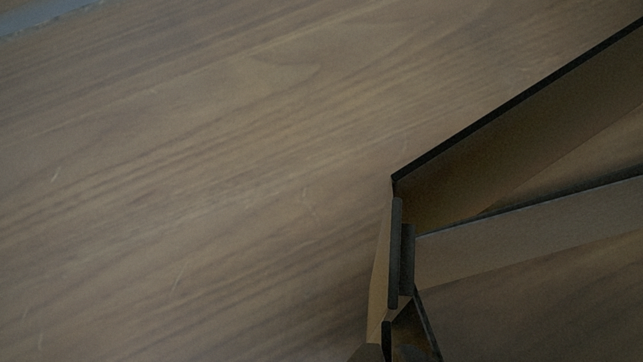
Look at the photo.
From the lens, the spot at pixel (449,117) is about 0.265 m away.
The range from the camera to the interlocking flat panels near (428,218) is 0.182 m.
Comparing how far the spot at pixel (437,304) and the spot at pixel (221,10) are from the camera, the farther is the spot at pixel (221,10).
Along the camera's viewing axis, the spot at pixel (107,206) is 0.254 m out.
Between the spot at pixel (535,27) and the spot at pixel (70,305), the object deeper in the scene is the spot at pixel (535,27).
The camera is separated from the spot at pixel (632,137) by 0.259 m.
